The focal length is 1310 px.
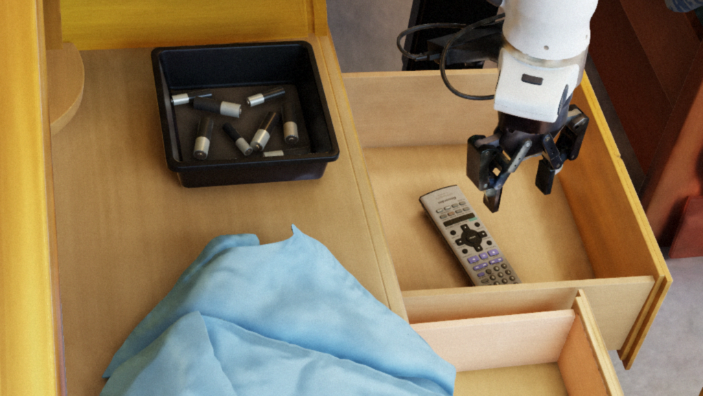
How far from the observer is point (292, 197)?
4.338ft

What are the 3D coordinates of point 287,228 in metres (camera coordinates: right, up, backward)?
(-0.063, -0.030, -1.295)

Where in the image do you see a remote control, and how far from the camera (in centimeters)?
(440, 203), 153.9 centimeters

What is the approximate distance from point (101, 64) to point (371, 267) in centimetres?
38.6

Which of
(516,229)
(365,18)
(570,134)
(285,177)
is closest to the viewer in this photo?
(285,177)

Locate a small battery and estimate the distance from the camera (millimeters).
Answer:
(237, 141), 1348 millimeters

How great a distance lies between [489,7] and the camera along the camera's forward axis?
1706 mm

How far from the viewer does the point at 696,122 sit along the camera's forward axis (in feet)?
6.919

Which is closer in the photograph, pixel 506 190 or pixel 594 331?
pixel 594 331

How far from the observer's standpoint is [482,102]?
1598 mm

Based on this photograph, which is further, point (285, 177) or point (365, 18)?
point (365, 18)

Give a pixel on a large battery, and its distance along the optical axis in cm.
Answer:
[203, 122], 135.3 cm

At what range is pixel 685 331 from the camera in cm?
223.7

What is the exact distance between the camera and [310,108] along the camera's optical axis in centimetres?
138.1

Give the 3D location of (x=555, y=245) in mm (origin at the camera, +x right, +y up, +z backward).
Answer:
(242, -56, -1556)

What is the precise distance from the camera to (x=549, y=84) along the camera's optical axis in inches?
50.29

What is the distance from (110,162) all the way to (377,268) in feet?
0.964

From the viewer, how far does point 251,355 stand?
113.5 centimetres

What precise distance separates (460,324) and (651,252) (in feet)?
0.761

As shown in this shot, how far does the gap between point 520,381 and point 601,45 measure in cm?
135.4
